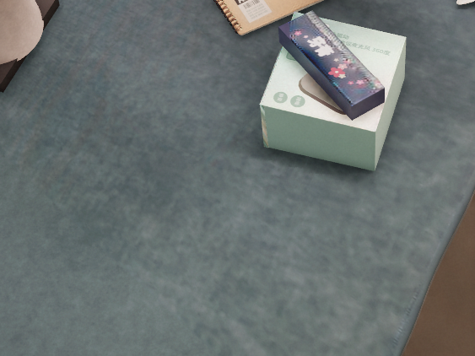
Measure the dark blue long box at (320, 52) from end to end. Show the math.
Physical size ≈ 16.8 cm
Edge pixels: (291, 20), (372, 108)
Size in the image = √((372 - 291)² + (108 - 20)²) = 120 px
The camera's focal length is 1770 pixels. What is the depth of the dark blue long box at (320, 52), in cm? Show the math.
Depth = focal length · physical size / size in the image = 1770 · 16.8 / 120 = 247.8 cm
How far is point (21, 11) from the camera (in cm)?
250.6
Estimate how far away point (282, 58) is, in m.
2.41
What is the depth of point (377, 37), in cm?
242.3
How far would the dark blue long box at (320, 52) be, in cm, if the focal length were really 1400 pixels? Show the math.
Depth = focal length · physical size / size in the image = 1400 · 16.8 / 120 = 196.0 cm
